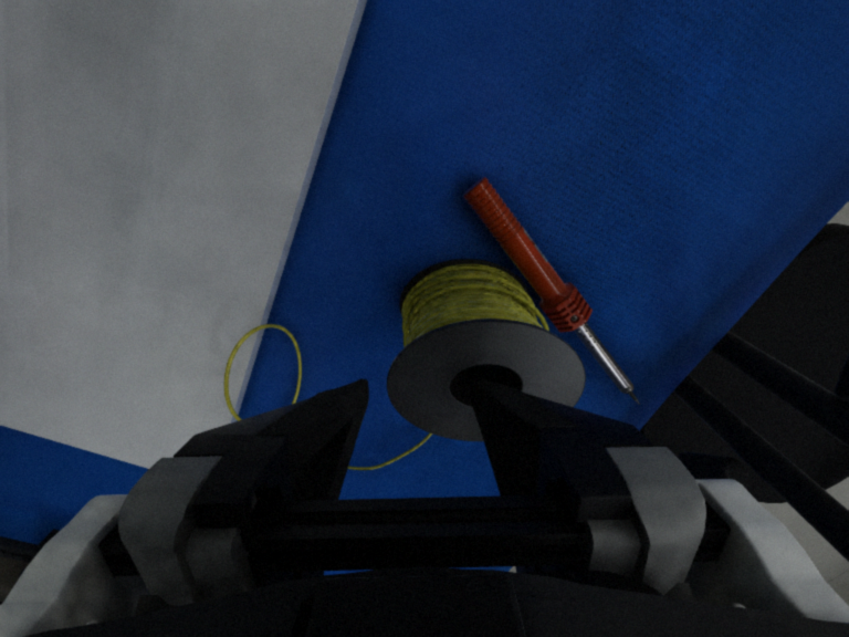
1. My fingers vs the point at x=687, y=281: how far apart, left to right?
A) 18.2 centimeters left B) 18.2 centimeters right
B
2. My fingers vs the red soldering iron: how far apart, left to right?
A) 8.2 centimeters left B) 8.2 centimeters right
B
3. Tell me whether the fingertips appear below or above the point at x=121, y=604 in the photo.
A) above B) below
A
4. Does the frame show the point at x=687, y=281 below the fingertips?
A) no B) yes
A
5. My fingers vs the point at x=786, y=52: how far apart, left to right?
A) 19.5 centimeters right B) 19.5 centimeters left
A
